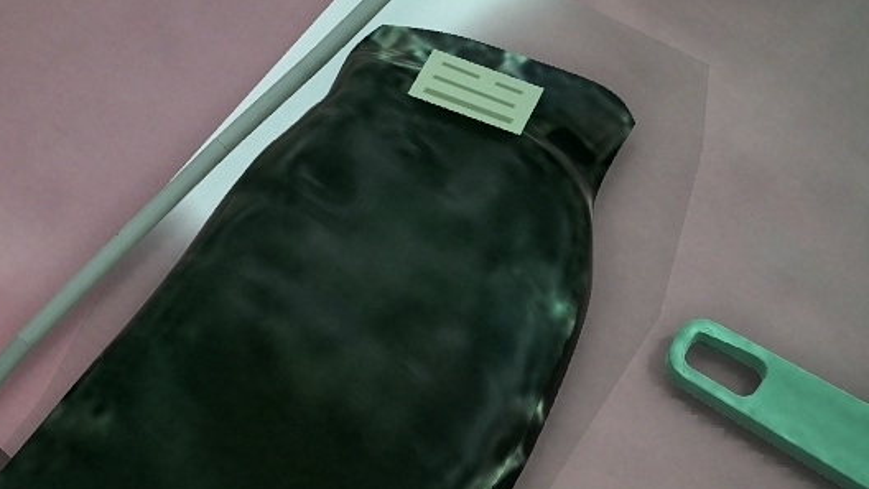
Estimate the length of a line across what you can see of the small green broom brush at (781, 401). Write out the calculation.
True span ≈ 2.3 cm
Opposite edges: (760, 436), (801, 369)
Span in pixels = √((801 - 760)² + (436 - 369)²) = 79 px
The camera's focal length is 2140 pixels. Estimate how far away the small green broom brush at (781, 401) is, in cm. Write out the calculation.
Distance = focal length · true span / span in pixels = 2140 · 2.3 / 79 = 62.3 cm
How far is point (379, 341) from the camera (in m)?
0.596
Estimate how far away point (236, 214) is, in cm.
61.8
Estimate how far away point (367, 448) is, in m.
0.585
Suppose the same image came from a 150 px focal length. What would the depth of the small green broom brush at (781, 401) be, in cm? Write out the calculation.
Distance = focal length · true span / span in pixels = 150 · 2.3 / 79 = 4.4 cm
